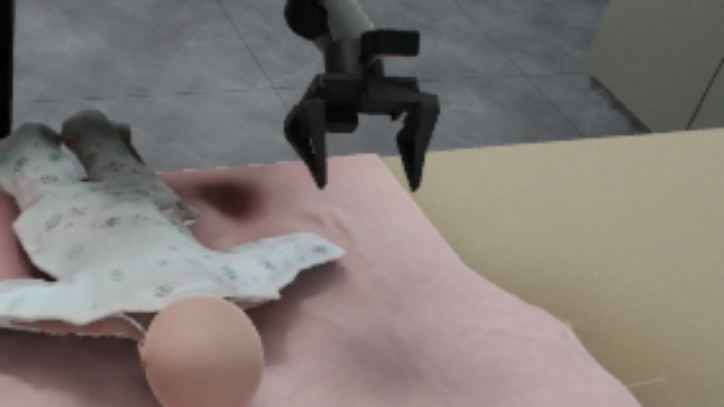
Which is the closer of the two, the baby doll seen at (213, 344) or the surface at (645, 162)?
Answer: baby doll seen at (213, 344)
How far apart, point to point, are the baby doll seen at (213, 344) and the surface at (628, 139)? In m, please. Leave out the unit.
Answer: 0.84
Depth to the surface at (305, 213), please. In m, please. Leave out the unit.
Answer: 1.26
